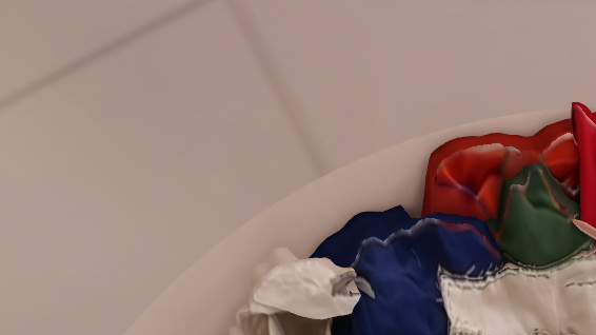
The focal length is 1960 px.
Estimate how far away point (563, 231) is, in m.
1.555
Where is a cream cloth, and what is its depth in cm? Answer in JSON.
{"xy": [286, 333], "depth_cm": 152.9}
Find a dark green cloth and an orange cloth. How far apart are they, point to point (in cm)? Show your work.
Dark green cloth: pixel (524, 198), depth ≈ 156.3 cm
Orange cloth: pixel (459, 190), depth ≈ 158.8 cm
Offset across the image ≈ 5.2 cm
Depth offset = 158.8 - 156.3 = 2.5 cm
Straight-line distance = √(offset across the image² + depth offset²) = √(5.2² + 2.5²) = 5.8 cm
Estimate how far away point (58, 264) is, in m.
2.310
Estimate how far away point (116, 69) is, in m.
2.342
